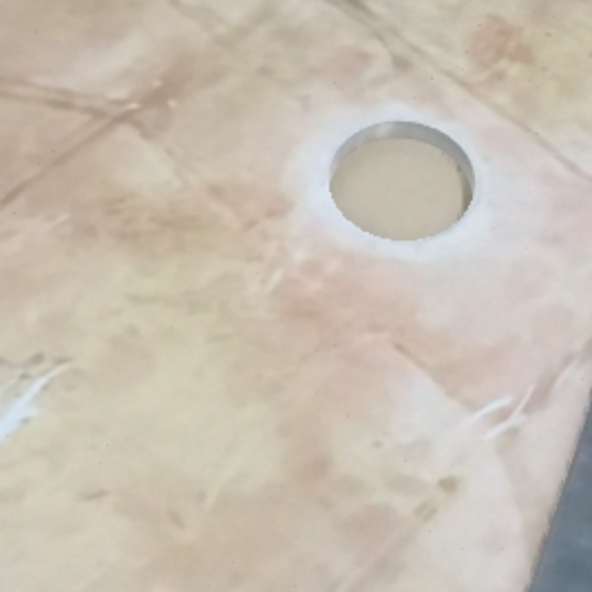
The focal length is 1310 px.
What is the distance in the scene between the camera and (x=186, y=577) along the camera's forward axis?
38.4 centimetres

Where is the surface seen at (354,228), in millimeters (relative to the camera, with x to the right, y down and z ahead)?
(20, -23, 446)

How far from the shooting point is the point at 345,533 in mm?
390

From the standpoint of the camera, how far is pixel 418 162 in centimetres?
47.3

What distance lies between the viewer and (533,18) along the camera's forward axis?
19.46 inches

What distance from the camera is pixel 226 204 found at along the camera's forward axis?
0.453 m

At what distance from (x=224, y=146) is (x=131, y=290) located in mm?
65

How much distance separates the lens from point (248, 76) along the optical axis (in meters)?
0.482

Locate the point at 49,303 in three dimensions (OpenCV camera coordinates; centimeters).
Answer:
(-8.0, 0.3, 43.4)

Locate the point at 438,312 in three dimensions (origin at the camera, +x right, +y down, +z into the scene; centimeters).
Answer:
(4.7, 0.6, 42.8)

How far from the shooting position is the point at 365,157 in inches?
18.68

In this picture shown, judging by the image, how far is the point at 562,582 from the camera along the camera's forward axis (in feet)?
1.231

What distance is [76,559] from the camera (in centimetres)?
38.8
